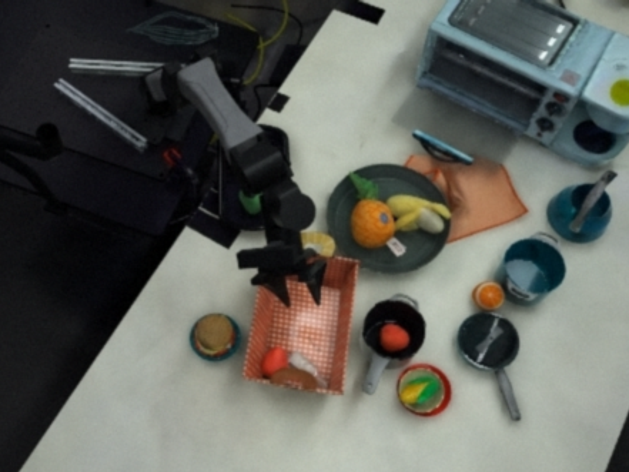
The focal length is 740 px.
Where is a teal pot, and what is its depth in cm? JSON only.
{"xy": [534, 258], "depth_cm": 148.0}
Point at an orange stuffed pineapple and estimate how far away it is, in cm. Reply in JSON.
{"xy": [374, 231], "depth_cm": 144.6}
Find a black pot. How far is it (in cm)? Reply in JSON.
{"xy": [382, 360], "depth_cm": 134.1}
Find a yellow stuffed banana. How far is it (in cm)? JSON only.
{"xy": [412, 214], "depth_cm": 147.7}
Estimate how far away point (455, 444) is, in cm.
135.4
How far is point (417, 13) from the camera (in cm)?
176.0
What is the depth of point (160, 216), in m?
1.603
